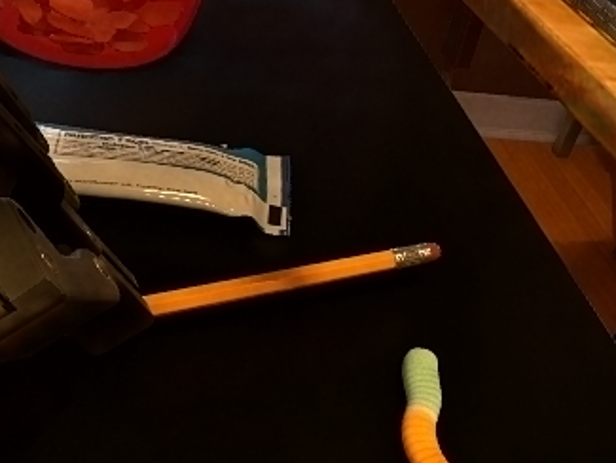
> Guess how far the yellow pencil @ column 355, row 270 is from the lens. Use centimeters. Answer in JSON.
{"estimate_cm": 28.7}
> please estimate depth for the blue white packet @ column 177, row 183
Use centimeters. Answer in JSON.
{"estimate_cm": 31.0}
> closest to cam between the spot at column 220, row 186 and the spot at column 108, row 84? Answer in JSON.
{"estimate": "spot at column 220, row 186"}
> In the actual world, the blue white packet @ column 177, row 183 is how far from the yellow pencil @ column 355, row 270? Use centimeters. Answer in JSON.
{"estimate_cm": 7.6}
